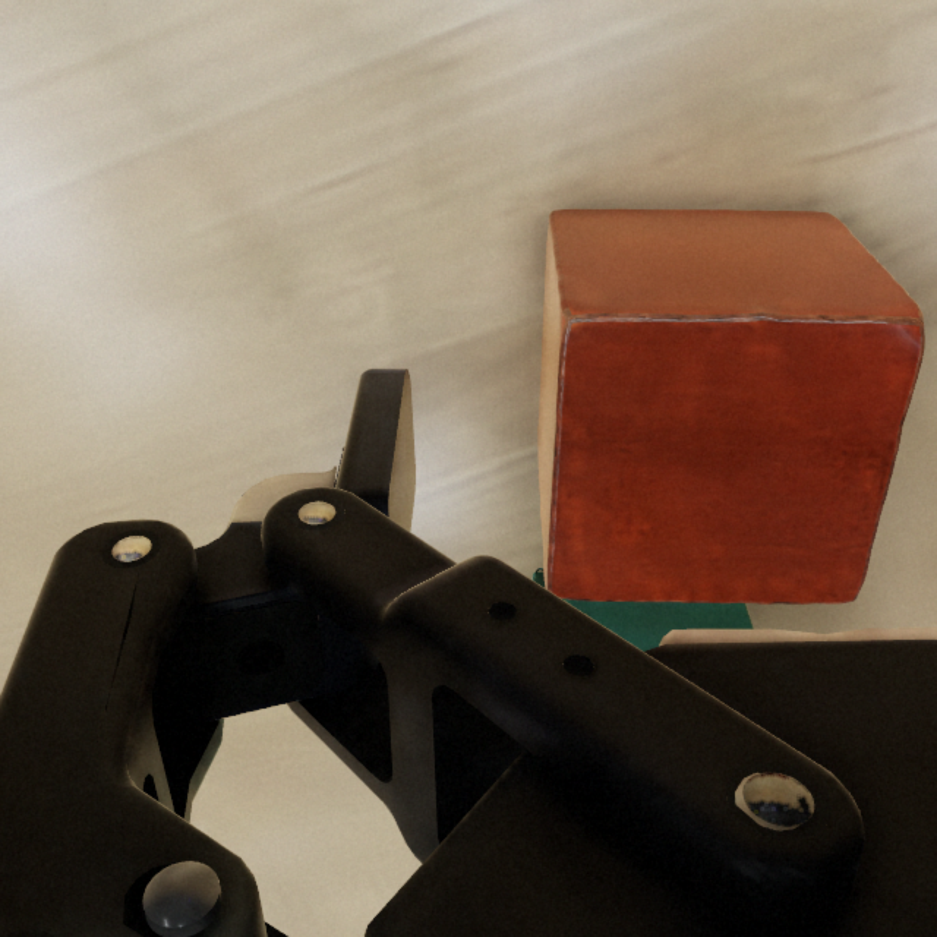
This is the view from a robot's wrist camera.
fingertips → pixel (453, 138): 58 millimeters
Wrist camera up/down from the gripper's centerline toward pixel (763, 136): up
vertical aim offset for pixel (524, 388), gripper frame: 17 millimeters down
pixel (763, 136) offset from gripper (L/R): 16 millimeters right
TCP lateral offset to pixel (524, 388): 23 millimeters left
